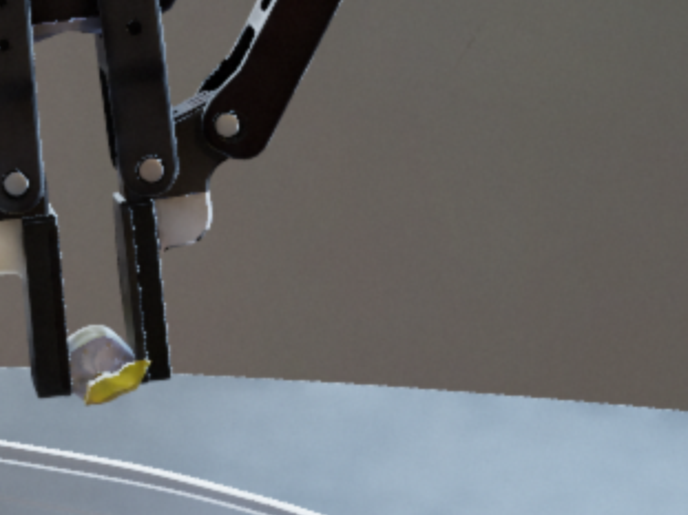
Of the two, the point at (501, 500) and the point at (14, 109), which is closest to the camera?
the point at (14, 109)
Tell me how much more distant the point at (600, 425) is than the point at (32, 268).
0.51 m
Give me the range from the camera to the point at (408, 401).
2.20 m
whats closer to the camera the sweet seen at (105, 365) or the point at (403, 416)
the sweet seen at (105, 365)
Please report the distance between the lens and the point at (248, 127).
1.68 m
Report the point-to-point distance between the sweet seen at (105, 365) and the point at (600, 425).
0.52 m
